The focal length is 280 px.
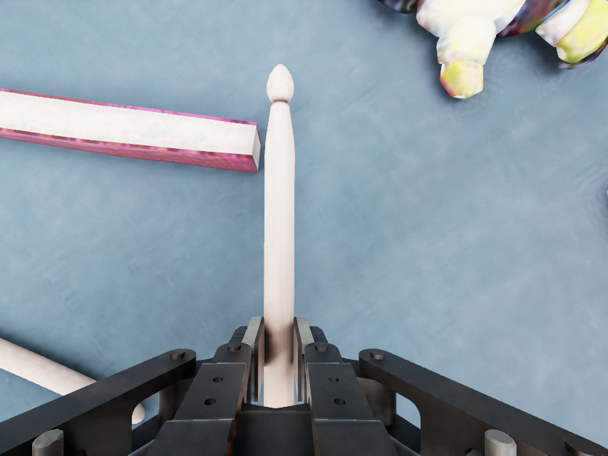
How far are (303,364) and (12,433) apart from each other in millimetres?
77

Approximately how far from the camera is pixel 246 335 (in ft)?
0.369

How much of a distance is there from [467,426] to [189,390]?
0.064 meters

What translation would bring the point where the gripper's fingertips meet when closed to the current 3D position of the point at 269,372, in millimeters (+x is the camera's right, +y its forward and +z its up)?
(-4, -5, -13)

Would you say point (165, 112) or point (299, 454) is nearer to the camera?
point (299, 454)

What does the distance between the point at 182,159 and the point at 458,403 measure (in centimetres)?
18.4

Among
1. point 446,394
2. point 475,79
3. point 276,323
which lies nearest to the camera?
point 446,394

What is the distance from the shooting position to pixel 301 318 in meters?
0.136

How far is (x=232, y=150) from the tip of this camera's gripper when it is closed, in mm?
110

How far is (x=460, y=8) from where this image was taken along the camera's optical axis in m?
0.186

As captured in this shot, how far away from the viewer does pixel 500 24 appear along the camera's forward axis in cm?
19.1

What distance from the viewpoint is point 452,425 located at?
69 millimetres

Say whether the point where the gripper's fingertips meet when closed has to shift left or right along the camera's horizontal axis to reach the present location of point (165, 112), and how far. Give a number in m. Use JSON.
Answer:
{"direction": "left", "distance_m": 0.072}

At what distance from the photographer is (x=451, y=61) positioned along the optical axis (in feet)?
0.646

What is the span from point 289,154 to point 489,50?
0.164 metres

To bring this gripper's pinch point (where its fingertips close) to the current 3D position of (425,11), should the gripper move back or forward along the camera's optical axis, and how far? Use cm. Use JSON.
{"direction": "forward", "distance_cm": 5.6}

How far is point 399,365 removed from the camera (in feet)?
0.293

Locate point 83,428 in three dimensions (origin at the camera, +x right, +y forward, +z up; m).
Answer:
(-0.051, 0.059, -0.046)

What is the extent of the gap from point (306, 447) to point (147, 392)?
0.048 metres

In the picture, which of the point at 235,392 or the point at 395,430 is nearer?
the point at 235,392

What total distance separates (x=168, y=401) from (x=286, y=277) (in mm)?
66

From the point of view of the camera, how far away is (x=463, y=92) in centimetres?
20.1

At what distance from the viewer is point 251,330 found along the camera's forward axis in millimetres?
118

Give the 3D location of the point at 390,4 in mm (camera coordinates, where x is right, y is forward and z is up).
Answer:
(55, 188, 147)

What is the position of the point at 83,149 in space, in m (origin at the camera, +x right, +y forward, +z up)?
(-0.157, 0.184, 0.055)

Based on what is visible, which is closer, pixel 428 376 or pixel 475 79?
pixel 428 376

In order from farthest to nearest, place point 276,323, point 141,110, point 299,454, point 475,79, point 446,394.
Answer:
point 475,79
point 141,110
point 276,323
point 446,394
point 299,454
